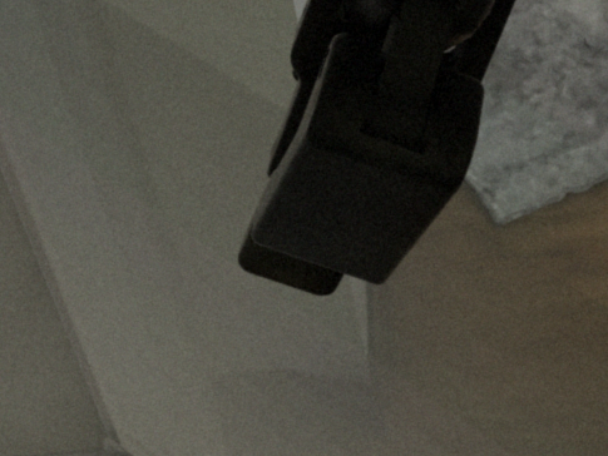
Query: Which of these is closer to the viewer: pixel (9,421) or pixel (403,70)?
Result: pixel (403,70)
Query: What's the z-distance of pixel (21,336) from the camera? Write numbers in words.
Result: one hundred sixty-five centimetres
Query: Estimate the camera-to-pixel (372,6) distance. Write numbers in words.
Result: thirty-four centimetres
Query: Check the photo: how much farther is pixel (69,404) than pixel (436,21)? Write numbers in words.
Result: one hundred forty centimetres
